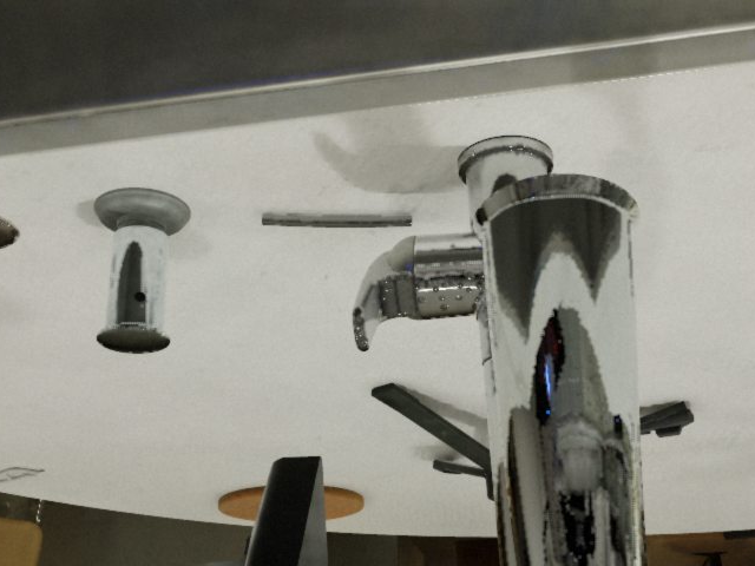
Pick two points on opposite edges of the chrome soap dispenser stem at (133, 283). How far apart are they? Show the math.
True size ≈ 6.9 cm
Opposite edges: (133, 225), (133, 353)
Size in the image = 353 - 225 = 128 px
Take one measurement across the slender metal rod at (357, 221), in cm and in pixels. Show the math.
True size ≈ 8.6 cm
Opposite edges: (262, 220), (412, 222)
Size in the image = √((412 - 262)² + (222 - 220)²) = 150 px
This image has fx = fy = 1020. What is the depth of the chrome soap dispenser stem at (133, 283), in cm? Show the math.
Distance from the camera = focal length · true size / size in the image = 1020 · 6.9 / 128 = 55.0 cm
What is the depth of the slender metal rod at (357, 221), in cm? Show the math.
Distance from the camera = focal length · true size / size in the image = 1020 · 8.6 / 150 = 58.5 cm
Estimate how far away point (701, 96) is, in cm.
49.4
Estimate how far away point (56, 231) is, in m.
0.598
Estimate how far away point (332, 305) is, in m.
0.717
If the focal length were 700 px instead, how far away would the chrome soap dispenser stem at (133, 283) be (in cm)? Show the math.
Distance from the camera = focal length · true size / size in the image = 700 · 6.9 / 128 = 37.7 cm
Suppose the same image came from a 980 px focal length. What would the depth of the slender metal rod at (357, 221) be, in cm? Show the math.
Distance from the camera = focal length · true size / size in the image = 980 · 8.6 / 150 = 56.2 cm
